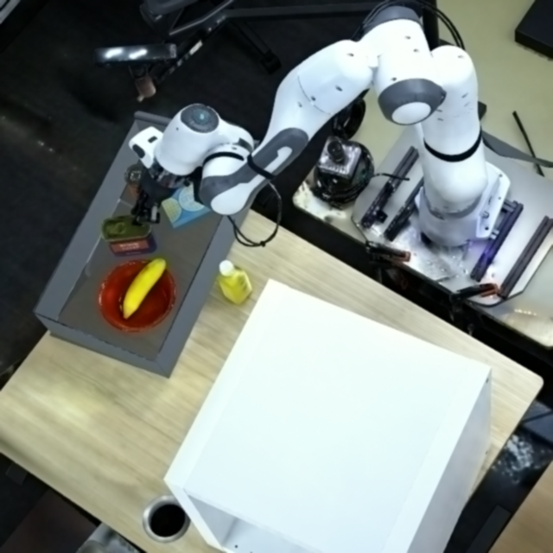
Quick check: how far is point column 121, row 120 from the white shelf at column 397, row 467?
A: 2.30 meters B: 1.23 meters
A: 2.30 meters
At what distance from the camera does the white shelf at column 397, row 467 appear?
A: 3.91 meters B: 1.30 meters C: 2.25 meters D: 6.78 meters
C: 2.25 meters
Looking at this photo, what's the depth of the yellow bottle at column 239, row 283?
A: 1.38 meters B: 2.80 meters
B: 2.80 meters
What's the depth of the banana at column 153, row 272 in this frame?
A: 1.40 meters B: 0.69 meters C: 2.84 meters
C: 2.84 meters
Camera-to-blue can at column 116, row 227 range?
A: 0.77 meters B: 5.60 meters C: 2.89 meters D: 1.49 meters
C: 2.89 meters
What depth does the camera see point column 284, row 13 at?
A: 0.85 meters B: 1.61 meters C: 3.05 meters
C: 3.05 meters
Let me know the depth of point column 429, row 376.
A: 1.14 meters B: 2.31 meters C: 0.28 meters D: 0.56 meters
B: 2.31 meters
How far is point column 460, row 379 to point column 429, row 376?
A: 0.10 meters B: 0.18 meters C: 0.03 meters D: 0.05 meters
D: 0.05 meters
